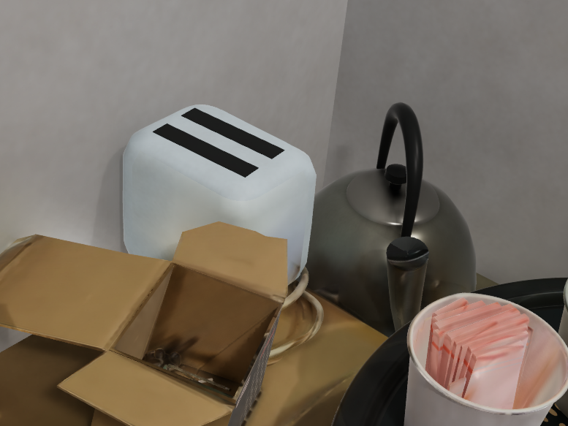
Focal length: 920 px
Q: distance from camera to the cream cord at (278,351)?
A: ~84.6 cm
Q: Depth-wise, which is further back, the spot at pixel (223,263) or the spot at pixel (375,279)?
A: the spot at pixel (375,279)
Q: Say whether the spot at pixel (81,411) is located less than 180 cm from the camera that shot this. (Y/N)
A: Y
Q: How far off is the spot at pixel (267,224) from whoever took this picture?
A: ~82.4 cm
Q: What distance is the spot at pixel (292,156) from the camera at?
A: ~84.3 cm
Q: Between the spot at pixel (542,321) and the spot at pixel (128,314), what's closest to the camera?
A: the spot at pixel (542,321)
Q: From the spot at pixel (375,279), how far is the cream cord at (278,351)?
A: ~16.5 cm
